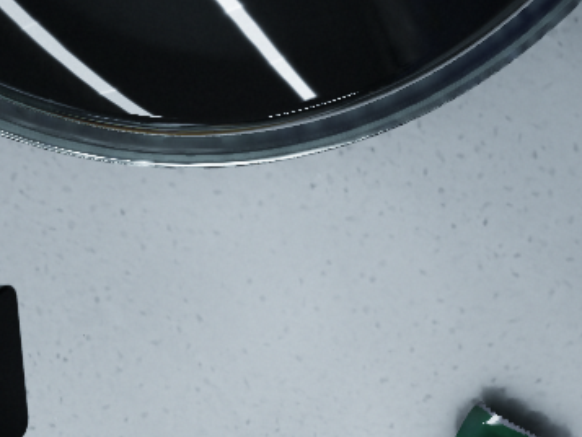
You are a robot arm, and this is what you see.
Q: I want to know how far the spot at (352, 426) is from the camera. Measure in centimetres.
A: 24.6 centimeters
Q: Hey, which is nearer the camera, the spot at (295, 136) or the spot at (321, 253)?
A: The spot at (295, 136)
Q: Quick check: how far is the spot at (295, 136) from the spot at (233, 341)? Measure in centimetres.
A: 11.9 centimeters
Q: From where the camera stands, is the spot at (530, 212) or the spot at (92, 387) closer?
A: The spot at (530, 212)
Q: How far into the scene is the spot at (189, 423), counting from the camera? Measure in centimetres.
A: 25.2 centimeters
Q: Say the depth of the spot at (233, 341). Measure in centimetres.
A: 23.9 centimeters
